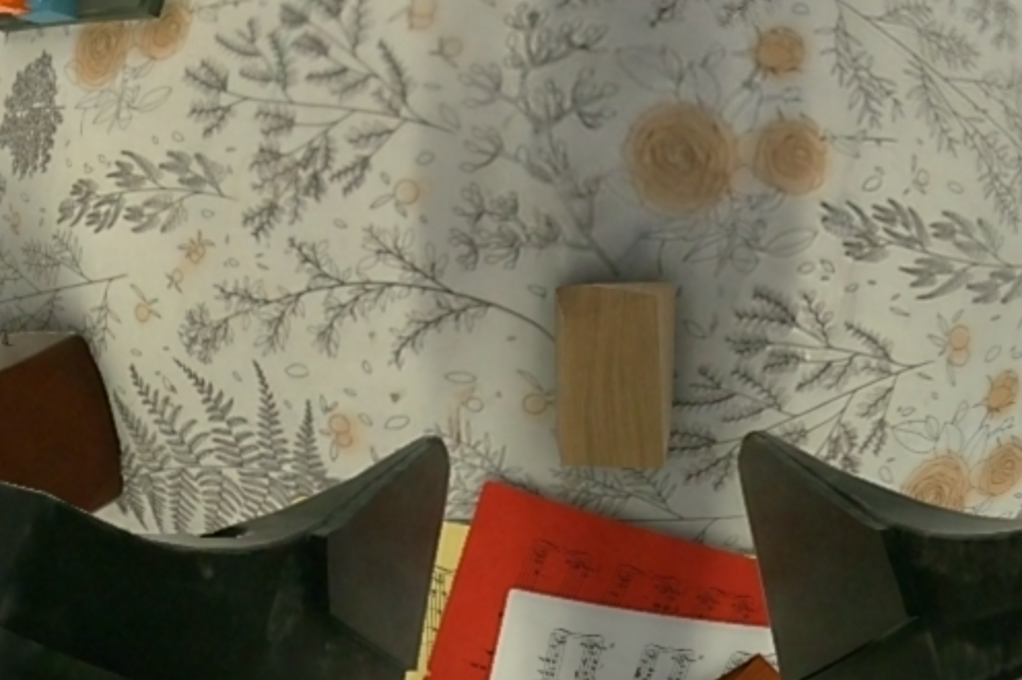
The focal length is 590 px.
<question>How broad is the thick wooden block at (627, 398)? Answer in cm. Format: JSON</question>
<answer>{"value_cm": 4.0}</answer>
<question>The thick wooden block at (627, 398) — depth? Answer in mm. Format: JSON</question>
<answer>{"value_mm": 191}</answer>
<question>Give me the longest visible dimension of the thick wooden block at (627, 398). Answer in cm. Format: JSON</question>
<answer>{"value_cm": 6.2}</answer>
